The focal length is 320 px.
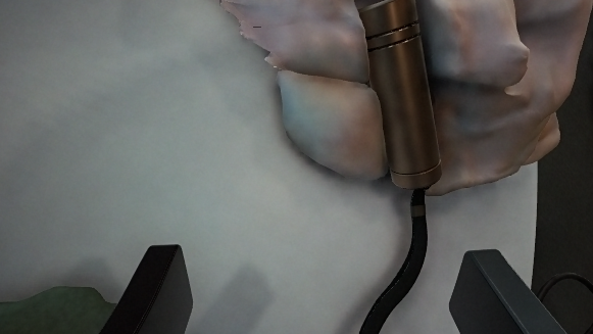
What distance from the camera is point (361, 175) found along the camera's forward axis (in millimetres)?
167

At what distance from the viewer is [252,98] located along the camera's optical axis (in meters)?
0.16

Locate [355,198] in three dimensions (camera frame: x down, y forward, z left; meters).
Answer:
(0.017, 0.171, -0.032)

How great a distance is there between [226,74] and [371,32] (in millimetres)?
69

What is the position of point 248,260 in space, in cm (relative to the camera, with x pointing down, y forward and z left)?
(4.2, 14.4, 2.1)

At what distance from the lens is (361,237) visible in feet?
0.55

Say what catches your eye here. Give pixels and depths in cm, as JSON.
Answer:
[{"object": "metal cylinder", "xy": [417, 137], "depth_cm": 14.8}]

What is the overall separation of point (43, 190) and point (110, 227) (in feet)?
0.09

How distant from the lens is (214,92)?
0.495 feet

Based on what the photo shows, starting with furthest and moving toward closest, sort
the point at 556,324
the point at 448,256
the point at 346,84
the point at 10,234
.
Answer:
the point at 448,256 > the point at 346,84 > the point at 10,234 > the point at 556,324

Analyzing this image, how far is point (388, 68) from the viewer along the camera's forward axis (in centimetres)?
13.7

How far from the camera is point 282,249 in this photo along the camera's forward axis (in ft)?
0.49

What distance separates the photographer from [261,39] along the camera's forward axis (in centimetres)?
16.3

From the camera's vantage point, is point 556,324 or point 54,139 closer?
point 556,324

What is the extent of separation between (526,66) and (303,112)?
9.1cm

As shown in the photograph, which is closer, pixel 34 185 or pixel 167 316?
pixel 167 316

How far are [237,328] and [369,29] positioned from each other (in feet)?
0.45

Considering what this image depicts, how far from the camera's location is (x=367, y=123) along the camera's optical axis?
147mm
